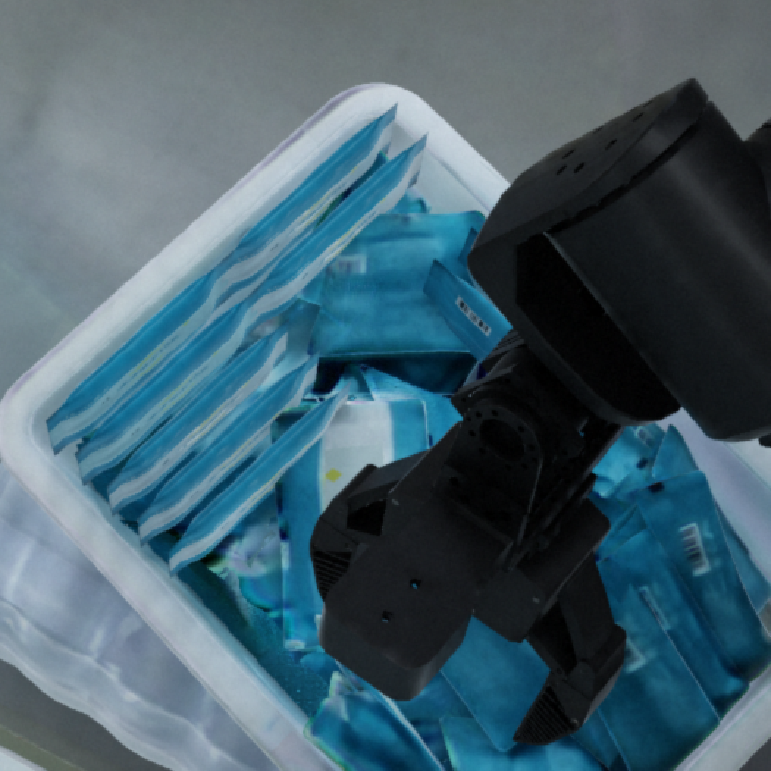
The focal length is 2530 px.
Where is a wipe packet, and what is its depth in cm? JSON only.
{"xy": [679, 514], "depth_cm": 138.2}
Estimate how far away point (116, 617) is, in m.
1.515
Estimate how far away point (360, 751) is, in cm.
132.9
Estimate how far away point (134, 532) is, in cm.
150.5
